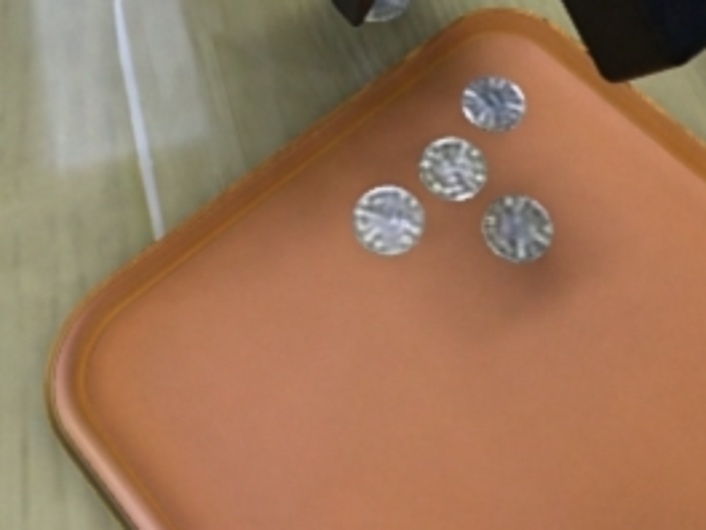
1. How far are pixel [627, 287] and the silver coin at [378, 231] from each other?
89 millimeters
2. At what distance from the camera does the silver coin at [378, 231] appear?
215 millimeters
3. Please determine whether pixel [330, 226] is closer to the camera than pixel [94, 480].
no
4. I'd like to know the distance between pixel [691, 223] and pixel [94, 480].
205 millimeters
5. Less than 450 millimeters between the lens and pixel [258, 410]?
yes
6. Kindly provide the distance between pixel [258, 410] and pixel [330, 226].
61 millimeters
